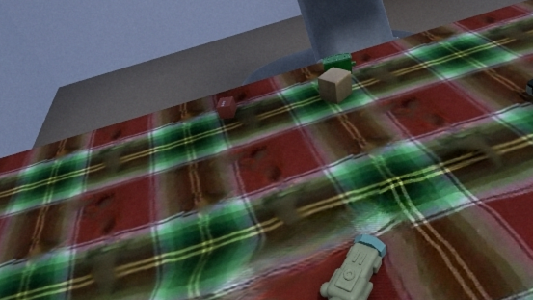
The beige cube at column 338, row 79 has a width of 35 mm.
